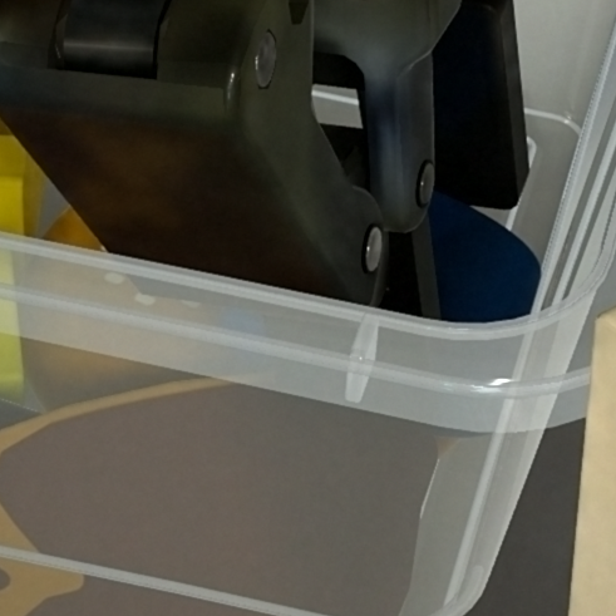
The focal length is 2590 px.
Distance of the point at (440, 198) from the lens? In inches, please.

14.0

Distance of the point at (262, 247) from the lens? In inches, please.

10.6

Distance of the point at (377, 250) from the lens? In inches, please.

11.3

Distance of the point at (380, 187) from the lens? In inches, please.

11.8

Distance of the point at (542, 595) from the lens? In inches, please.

13.9

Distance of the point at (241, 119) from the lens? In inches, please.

9.5

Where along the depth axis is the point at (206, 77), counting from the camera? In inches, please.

9.4

